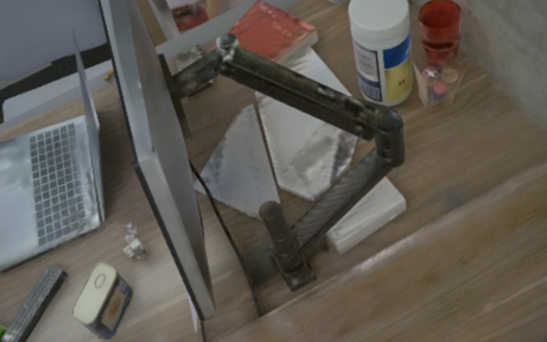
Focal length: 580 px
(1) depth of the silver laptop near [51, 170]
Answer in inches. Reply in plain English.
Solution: From the look of it, the silver laptop near [51, 170] is 49 inches from the camera.
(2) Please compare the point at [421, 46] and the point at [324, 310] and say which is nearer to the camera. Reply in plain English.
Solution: Checking the point at [421, 46] against the point at [324, 310], the one with less depth is the point at [324, 310].
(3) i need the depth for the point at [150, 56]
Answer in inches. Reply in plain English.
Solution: In this image, the depth of the point at [150, 56] is roughly 32 inches.
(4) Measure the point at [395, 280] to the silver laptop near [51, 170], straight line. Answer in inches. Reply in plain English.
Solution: The distance separating the point at [395, 280] and the silver laptop near [51, 170] is roughly 30 inches.
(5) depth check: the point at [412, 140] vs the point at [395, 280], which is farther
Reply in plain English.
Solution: Comparing the point at [412, 140] with the point at [395, 280], the object at greater depth is the point at [412, 140].
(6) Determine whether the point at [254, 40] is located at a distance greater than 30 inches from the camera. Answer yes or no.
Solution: Yes.
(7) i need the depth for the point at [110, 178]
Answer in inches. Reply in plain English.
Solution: The estimated depth of the point at [110, 178] from the camera is 48 inches.
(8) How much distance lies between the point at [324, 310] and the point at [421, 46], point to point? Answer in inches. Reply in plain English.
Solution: Taking depth into account, the point at [324, 310] and the point at [421, 46] are 25 inches apart.
